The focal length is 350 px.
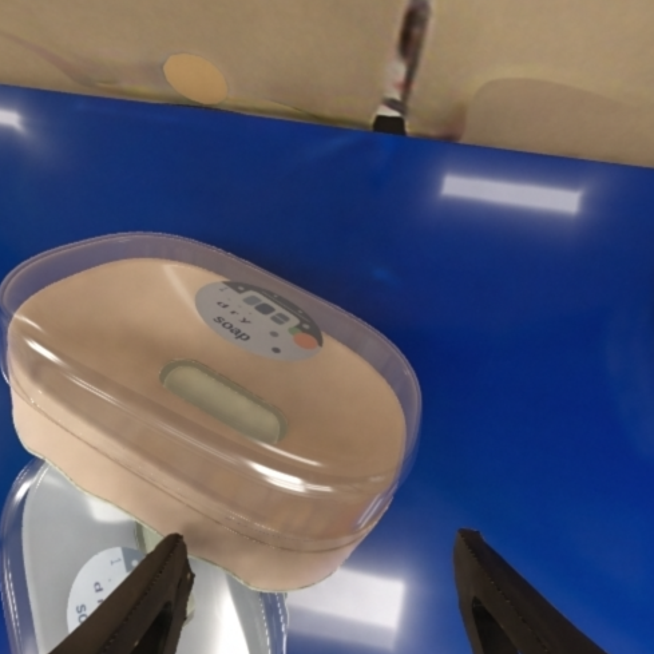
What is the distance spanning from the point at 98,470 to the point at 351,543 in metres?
0.072

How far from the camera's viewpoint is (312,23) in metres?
0.212

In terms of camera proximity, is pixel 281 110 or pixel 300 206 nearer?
pixel 300 206

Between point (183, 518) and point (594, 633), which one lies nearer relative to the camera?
point (183, 518)

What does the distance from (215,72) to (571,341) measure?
30.5cm

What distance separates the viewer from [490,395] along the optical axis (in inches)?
8.86

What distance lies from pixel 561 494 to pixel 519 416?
52mm

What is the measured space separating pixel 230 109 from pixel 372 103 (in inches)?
4.73

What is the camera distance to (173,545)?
7.9 centimetres

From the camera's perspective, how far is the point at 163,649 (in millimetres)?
69

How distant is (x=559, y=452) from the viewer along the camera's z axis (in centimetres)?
21.8

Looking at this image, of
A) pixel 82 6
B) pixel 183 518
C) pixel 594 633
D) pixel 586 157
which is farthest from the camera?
pixel 586 157

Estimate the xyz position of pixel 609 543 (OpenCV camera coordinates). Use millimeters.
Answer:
(169, 132, 207)

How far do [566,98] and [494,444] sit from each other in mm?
209

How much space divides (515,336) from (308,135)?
0.195 meters

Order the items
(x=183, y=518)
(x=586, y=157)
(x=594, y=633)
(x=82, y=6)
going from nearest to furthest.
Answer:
1. (x=183, y=518)
2. (x=594, y=633)
3. (x=82, y=6)
4. (x=586, y=157)

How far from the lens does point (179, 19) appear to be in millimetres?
232

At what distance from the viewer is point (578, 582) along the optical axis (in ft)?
0.662

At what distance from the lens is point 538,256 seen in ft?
0.803

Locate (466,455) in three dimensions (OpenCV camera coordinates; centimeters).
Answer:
(8.6, 8.3, 21.7)

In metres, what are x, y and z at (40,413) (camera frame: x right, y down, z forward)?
(-0.075, 0.024, 0.087)

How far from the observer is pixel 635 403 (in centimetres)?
22.5

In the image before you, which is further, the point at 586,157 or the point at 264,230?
the point at 586,157
